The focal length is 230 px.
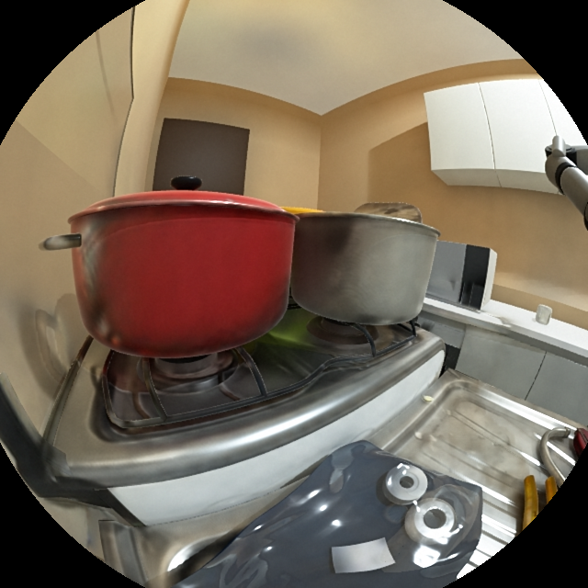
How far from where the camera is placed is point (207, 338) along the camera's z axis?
0.512ft

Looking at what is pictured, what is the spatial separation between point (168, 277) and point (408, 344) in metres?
0.329

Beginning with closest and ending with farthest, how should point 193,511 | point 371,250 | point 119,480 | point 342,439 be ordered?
point 119,480 < point 193,511 < point 342,439 < point 371,250

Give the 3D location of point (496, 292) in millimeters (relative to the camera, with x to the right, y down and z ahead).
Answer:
(1218, -8, 981)

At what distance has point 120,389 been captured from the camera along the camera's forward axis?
162 mm

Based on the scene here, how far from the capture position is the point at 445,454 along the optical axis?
0.560ft

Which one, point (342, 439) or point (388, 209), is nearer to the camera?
point (342, 439)

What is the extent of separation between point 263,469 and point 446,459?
20.0cm

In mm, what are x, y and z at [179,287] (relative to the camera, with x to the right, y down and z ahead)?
(-76, -5, 137)

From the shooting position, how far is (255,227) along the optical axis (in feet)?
0.533

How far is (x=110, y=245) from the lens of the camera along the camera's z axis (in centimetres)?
11.5

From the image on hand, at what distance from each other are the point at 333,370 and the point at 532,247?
1.436 meters

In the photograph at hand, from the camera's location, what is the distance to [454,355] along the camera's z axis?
122.4cm

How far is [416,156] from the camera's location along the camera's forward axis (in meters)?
1.300

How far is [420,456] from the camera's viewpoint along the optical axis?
0.177m

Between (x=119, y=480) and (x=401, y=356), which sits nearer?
(x=119, y=480)

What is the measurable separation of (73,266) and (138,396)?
0.431ft
